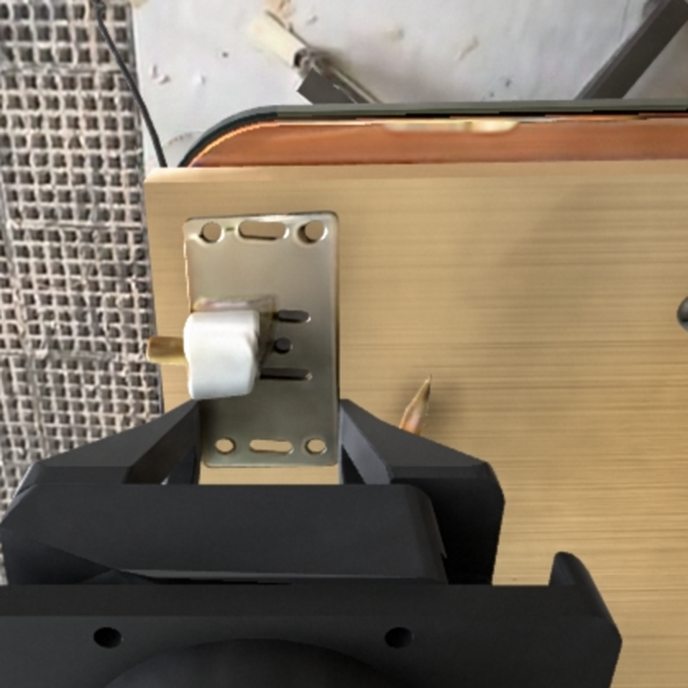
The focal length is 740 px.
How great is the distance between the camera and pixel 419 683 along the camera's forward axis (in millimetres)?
106

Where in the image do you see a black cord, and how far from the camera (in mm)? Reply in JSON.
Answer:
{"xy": [135, 89], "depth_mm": 701}

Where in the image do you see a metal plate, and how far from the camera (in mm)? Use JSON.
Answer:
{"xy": [252, 307], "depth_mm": 184}

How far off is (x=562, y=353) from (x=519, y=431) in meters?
0.03

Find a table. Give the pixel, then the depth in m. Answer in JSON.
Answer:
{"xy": [682, 132], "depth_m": 0.236}

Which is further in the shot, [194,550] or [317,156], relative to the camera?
[317,156]

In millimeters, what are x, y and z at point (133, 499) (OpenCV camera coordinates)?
(-35, 26, 119)

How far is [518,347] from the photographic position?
0.804ft

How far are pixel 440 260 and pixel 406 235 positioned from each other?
0.01 m

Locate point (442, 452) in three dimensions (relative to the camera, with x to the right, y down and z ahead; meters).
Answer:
(0.018, 0.020, 0.140)

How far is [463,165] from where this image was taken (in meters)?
0.23

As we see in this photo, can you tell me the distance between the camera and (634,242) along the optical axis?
231 millimetres

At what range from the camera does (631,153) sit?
0.24m

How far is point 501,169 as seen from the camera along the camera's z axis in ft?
0.74

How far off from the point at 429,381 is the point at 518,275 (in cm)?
4.4

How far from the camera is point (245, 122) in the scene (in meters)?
0.23

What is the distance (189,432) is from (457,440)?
11.3cm

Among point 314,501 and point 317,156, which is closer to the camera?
point 314,501

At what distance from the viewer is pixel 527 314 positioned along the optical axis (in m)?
0.24

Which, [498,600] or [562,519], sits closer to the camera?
[498,600]
